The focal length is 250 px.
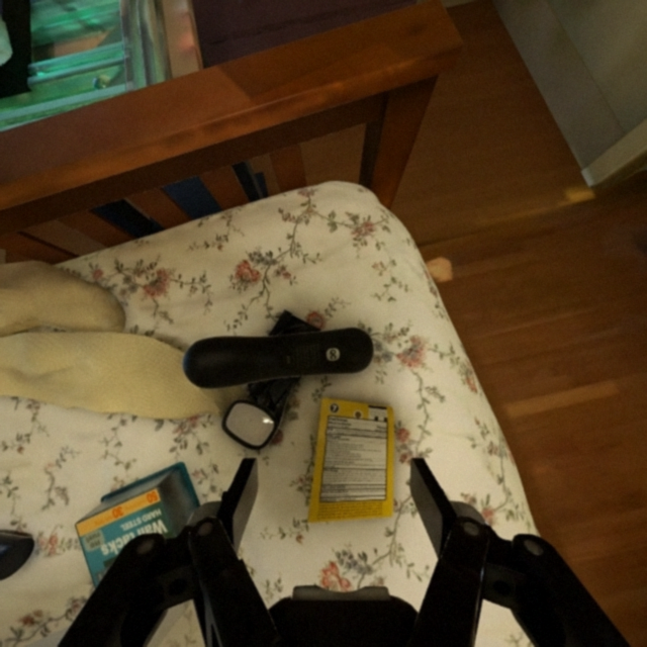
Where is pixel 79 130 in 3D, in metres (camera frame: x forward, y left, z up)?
(0.228, 0.227, 0.179)

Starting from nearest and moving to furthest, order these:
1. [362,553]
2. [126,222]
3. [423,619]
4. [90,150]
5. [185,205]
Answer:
[423,619] < [90,150] < [362,553] < [126,222] < [185,205]

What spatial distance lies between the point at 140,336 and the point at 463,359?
0.382m

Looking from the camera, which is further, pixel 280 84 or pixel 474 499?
pixel 474 499

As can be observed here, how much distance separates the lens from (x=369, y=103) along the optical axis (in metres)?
0.273

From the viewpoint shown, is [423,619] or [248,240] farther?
[248,240]

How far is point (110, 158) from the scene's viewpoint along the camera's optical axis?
0.743ft

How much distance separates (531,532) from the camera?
0.270 metres

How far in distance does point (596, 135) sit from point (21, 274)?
6.506ft

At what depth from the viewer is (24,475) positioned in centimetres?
28.9

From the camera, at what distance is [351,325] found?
298mm

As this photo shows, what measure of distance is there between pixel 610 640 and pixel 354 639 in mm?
65

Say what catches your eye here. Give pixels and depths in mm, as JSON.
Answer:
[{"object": "yellow package", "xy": [343, 473], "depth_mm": 243}, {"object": "black handheld gadget", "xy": [351, 350], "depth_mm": 255}]

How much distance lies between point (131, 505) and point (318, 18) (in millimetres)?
1722

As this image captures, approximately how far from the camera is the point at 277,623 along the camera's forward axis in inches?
2.68

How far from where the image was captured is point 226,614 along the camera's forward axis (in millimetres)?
65

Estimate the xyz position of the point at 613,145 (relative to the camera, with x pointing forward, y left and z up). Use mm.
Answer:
(1074, -1268, 781)

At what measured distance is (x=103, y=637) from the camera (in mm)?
64
